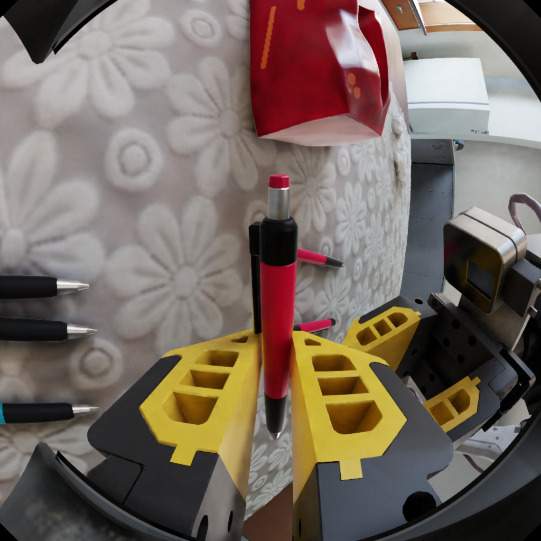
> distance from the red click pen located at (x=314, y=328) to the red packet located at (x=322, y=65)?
roughly 0.220 metres
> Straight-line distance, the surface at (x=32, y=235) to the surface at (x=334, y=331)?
roughly 0.308 metres
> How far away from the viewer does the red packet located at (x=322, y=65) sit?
roughly 0.105 metres
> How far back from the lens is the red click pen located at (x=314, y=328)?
roughly 0.245 metres
